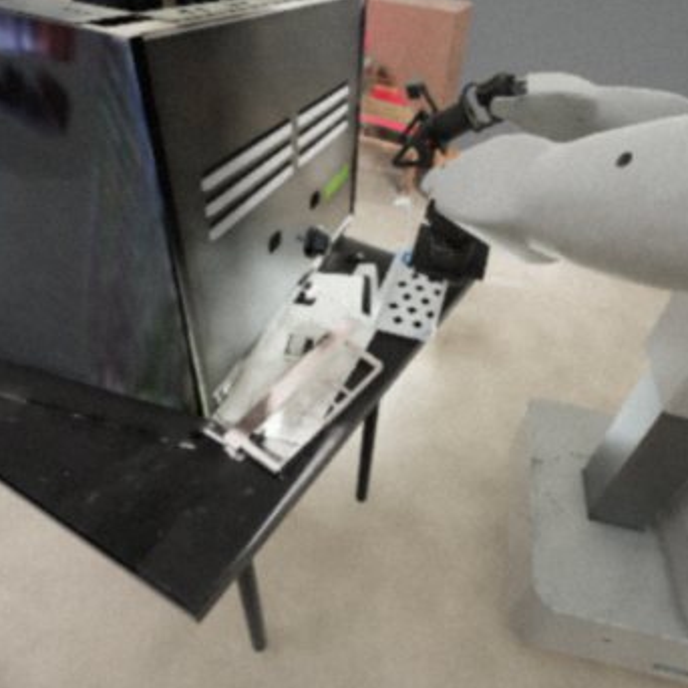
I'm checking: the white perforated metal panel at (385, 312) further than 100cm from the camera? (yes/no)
No
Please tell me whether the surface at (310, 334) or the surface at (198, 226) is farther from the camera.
The surface at (310, 334)
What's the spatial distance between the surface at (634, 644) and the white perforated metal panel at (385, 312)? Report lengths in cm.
80.1cm
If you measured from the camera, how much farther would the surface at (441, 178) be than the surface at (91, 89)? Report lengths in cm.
12.8cm
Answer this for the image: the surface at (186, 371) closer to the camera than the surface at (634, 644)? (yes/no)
Yes
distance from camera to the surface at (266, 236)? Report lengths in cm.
57.6cm
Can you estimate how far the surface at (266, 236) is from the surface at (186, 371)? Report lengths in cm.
18.0cm
